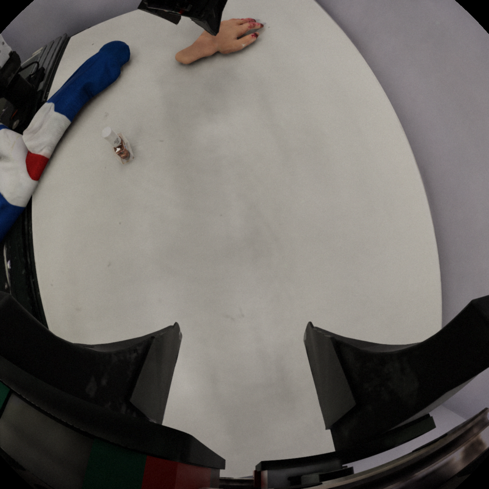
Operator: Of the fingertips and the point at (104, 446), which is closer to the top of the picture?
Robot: The fingertips.
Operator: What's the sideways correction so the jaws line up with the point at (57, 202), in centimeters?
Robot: 29.8 centimeters to the left.
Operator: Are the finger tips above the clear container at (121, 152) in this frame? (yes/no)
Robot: No.
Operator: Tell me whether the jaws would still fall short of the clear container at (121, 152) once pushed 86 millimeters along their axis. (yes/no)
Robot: Yes.
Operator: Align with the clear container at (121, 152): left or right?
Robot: Left.
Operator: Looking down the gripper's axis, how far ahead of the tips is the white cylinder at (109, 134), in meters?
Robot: 0.166 meters.
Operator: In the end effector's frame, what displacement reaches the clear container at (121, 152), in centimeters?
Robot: 16.2 centimeters to the left, 8.4 centimeters up, 19.0 centimeters forward.
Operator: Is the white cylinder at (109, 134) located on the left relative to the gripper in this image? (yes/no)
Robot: Yes.
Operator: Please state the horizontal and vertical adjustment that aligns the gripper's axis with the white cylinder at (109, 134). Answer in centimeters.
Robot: 16.2 centimeters to the left, 11.1 centimeters up.
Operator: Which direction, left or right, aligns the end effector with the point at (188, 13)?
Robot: Left.
